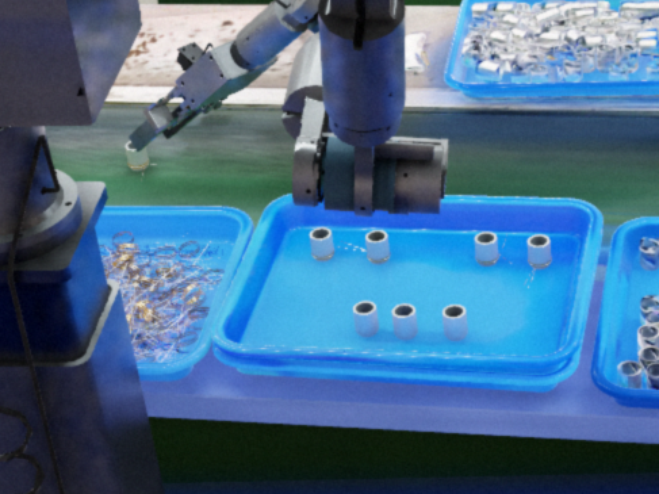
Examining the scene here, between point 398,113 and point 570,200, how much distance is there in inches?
19.51

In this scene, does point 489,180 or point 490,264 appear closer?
point 490,264

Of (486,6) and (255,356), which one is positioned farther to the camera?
(486,6)

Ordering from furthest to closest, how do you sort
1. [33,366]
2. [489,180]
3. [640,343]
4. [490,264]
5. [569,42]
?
1. [569,42]
2. [489,180]
3. [490,264]
4. [640,343]
5. [33,366]

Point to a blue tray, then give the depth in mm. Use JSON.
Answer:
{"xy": [491, 376], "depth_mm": 1977}

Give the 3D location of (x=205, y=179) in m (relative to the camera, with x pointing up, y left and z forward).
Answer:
(0.083, 0.151, 2.423)

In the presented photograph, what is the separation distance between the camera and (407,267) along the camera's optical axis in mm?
2176

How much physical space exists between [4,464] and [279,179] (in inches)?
23.42

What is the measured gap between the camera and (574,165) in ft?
7.734

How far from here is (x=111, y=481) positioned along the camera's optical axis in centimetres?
195.5

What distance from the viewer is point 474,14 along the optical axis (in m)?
2.611

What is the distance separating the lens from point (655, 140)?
2.385 metres

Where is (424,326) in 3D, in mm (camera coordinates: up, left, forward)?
(-84, -100, 2082)

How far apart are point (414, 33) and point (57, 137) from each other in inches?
19.46

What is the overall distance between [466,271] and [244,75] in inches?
12.93

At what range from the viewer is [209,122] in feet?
8.322

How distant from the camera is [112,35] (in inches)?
68.57

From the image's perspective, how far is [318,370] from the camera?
201.8 centimetres
